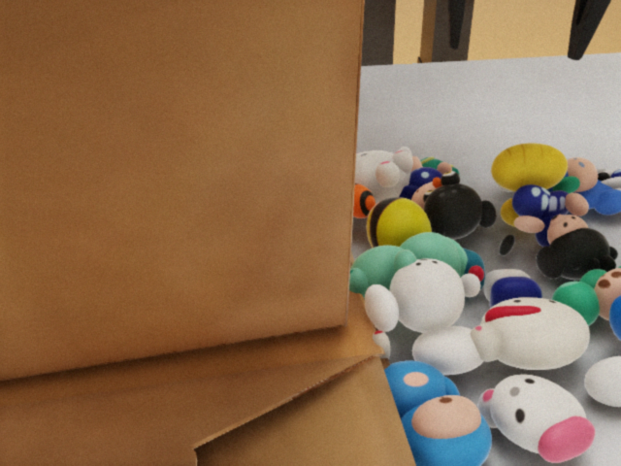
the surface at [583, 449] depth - 22.4cm
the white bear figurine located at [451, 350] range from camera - 25.5cm
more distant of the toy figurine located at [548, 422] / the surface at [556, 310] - the surface at [556, 310]
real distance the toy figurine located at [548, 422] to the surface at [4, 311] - 19.4cm
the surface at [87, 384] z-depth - 24.0cm
